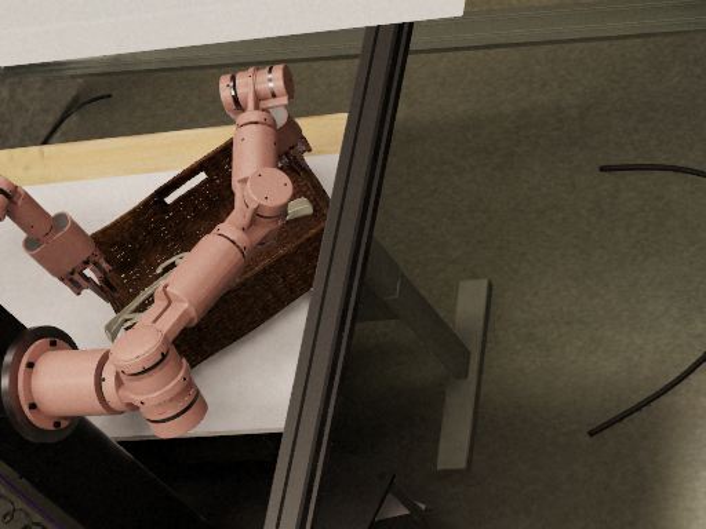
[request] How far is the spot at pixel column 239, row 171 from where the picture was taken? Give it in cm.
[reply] About 399 centimeters.
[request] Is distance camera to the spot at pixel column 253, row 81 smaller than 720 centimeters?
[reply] Yes
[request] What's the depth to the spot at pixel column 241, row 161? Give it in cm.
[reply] Roughly 400 centimeters from the viewpoint.
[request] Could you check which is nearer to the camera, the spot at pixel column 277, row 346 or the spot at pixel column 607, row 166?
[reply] The closer one is the spot at pixel column 277, row 346.
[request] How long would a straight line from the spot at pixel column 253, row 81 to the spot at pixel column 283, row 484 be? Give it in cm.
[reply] ~139 centimeters
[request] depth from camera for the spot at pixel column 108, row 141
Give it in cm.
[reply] Somewhere near 483 centimeters.
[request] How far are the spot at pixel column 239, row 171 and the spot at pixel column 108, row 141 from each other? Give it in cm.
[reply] The distance is about 88 centimeters.
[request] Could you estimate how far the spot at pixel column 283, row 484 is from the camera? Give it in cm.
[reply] Roughly 277 centimeters.
